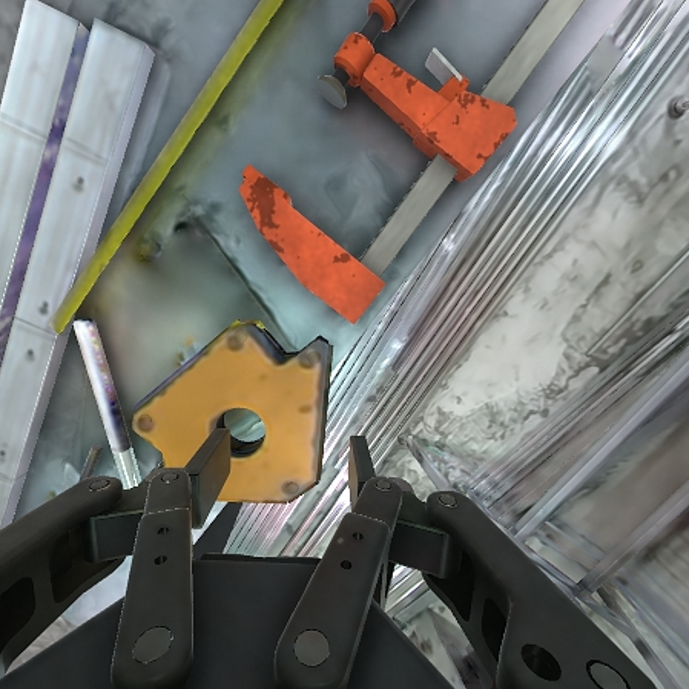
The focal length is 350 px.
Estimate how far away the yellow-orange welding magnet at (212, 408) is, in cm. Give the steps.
Actual size ≈ 10.6 cm
Edges: (139, 401), (326, 419)
Size in the image = √((326 − 139)² + (419 − 401)²) = 188 px
Depth = focal length × actual size / size in the image = 350 × 10.6 / 188 = 19.7 cm
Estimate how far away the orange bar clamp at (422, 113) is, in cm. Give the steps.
Actual size ≈ 8.4 cm
Edges: (338, 50), (486, 161)
Size in the image = √((486 − 338)² + (161 − 50)²) = 185 px
Depth = focal length × actual size / size in the image = 350 × 8.4 / 185 = 15.9 cm
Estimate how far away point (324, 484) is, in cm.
116.3
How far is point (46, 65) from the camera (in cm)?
16.9
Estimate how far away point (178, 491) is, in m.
0.102
